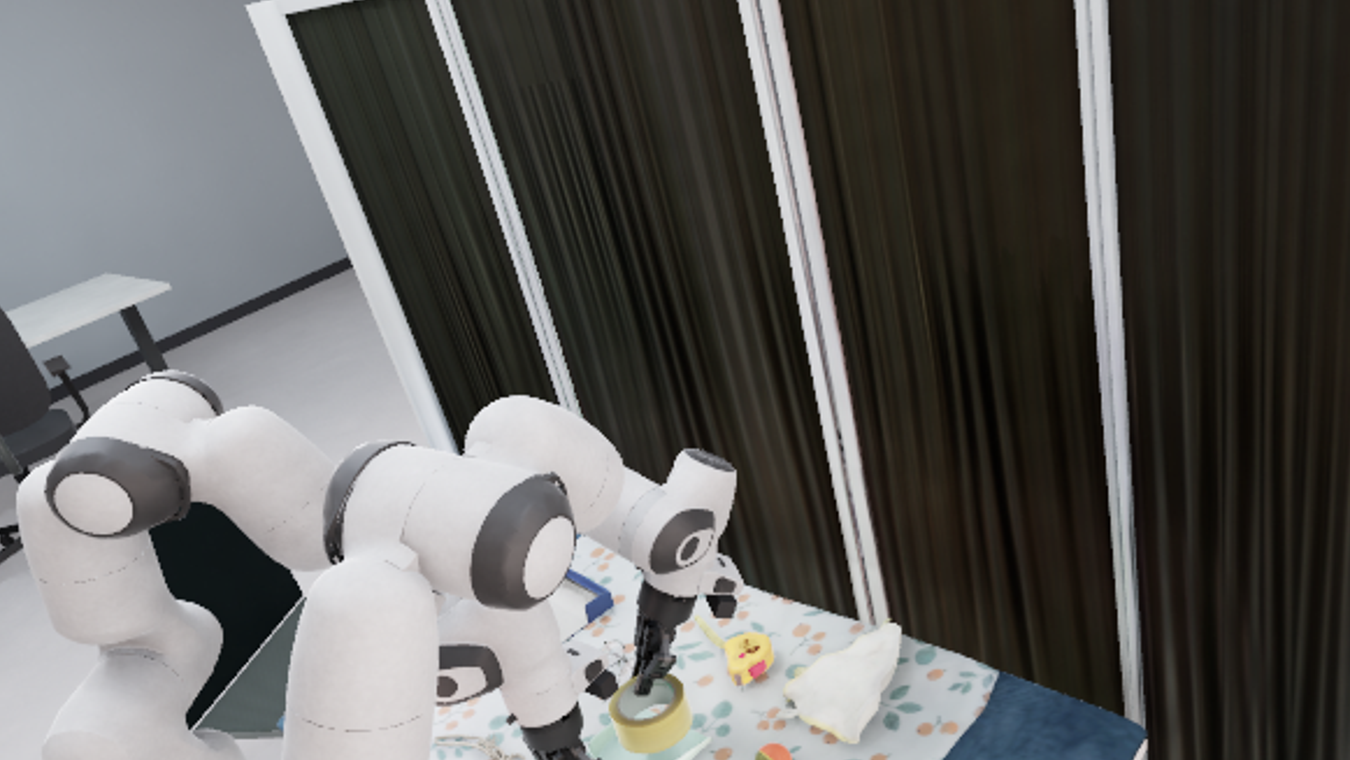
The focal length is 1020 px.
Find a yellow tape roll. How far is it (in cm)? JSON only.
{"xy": [637, 733], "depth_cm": 128.9}
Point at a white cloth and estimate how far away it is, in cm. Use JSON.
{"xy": [814, 689], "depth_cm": 139.6}
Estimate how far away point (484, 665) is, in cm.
113.4
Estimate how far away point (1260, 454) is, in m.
1.19
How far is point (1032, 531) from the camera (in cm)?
159.2
